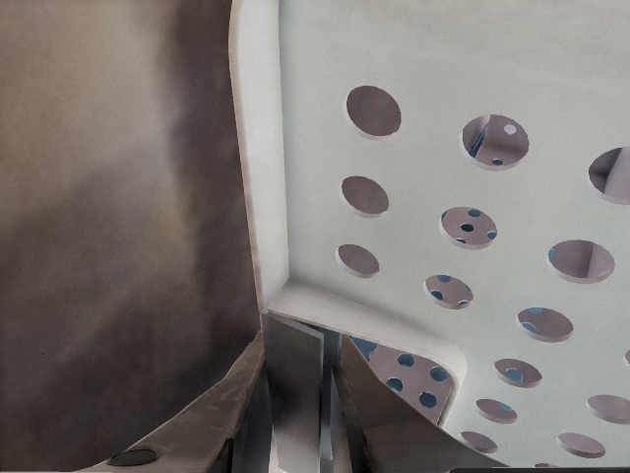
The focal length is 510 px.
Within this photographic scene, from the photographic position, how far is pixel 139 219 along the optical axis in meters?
0.082

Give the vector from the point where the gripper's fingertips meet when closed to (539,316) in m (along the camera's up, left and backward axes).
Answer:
(-0.015, -0.117, -0.116)

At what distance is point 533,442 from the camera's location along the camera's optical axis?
0.101 metres

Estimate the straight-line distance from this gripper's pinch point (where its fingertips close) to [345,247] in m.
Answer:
0.056

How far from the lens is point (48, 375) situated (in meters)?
0.078

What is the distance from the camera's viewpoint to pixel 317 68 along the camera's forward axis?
6.7 centimetres

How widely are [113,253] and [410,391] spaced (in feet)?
0.594

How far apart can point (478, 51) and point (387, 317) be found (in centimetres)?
5.2

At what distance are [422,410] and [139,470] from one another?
0.181 m

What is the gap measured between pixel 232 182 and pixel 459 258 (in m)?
0.048

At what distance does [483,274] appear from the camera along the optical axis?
78 millimetres

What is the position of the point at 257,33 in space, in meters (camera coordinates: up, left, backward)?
(0.024, 0.007, -0.061)

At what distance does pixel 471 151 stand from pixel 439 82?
1.067 ft

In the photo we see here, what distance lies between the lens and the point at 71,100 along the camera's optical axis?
0.062 m

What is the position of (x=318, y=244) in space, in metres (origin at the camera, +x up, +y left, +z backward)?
(-0.001, -0.001, -0.090)

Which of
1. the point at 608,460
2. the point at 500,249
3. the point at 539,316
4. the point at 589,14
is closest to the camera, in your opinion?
the point at 589,14

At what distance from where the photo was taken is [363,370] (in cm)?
11.1

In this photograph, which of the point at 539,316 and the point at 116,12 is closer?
the point at 116,12

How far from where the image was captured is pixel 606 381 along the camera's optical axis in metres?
0.081

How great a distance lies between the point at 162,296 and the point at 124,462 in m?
0.035

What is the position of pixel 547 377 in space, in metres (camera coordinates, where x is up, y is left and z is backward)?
(-0.024, -0.040, -0.087)

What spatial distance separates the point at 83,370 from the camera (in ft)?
0.278

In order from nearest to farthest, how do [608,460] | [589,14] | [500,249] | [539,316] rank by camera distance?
[589,14]
[500,249]
[608,460]
[539,316]

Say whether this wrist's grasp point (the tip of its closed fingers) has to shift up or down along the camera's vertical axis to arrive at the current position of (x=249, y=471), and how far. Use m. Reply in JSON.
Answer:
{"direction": "down", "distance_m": 0.018}

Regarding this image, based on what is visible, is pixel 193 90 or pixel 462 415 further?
pixel 462 415

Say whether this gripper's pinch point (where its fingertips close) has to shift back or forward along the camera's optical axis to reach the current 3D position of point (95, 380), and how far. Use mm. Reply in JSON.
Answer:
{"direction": "back", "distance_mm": 52}

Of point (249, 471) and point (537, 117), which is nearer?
point (537, 117)
